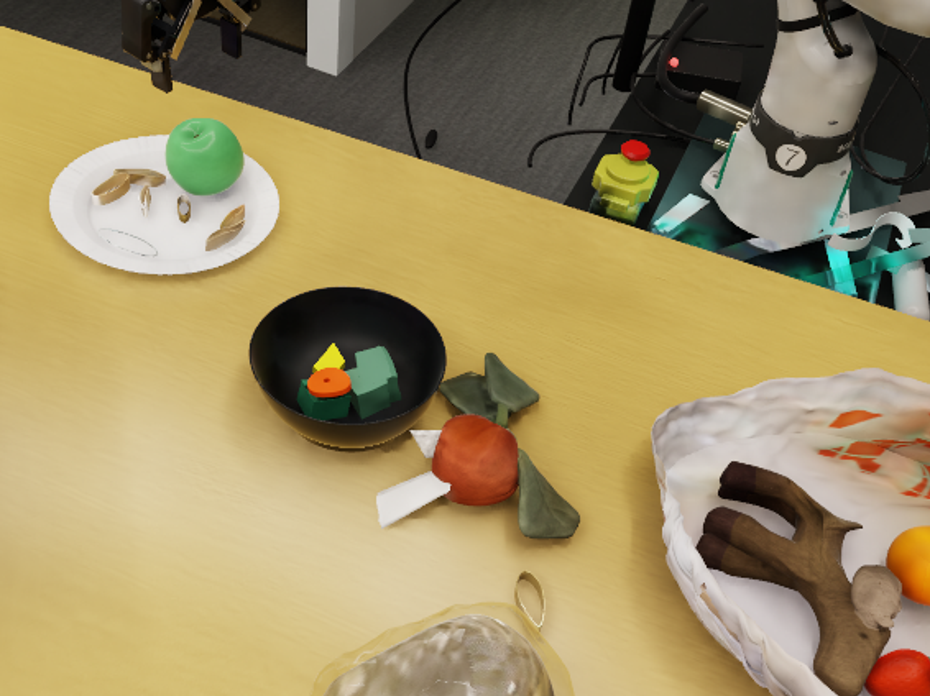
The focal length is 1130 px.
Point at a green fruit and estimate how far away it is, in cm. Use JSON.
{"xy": [193, 160], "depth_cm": 114.5}
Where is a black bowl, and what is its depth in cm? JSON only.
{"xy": [308, 312], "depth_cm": 103.9}
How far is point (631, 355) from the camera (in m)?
1.131
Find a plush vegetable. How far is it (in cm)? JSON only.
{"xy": [485, 475], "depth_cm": 93.0}
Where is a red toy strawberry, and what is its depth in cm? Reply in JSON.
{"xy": [902, 670], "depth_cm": 86.8}
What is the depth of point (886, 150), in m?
1.582
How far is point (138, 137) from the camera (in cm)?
125.3
